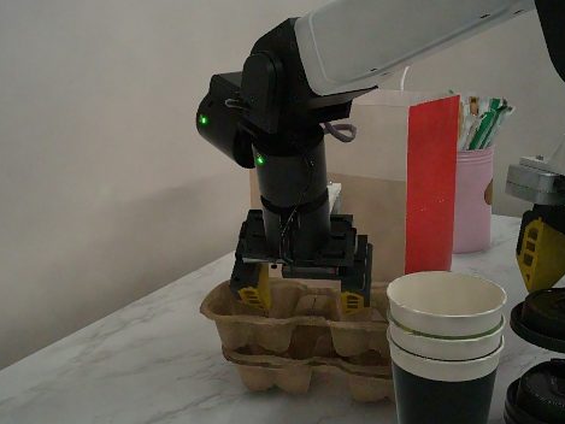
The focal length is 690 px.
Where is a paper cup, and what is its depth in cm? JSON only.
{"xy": [427, 305], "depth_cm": 56.8}
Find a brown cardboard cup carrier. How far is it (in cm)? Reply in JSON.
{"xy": [365, 384], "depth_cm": 63.0}
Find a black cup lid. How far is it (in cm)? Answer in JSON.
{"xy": [549, 328], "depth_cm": 51.9}
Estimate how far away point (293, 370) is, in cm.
63.2
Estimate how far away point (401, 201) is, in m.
0.678
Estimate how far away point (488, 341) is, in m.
0.495
